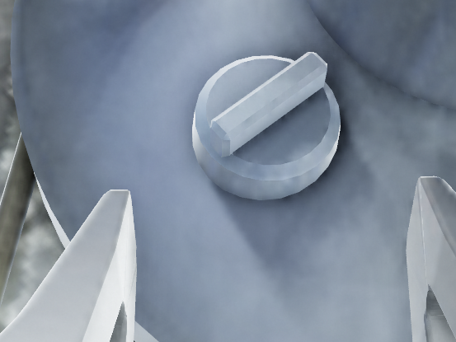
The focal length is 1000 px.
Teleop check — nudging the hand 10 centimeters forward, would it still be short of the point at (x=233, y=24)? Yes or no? No.
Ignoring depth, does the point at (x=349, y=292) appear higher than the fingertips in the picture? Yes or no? No.
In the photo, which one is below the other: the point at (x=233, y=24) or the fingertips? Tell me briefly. The fingertips appear below the point at (x=233, y=24) in the photo.
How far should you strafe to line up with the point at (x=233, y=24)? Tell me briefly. For the point at (x=233, y=24): 0.5 centimeters to the left.
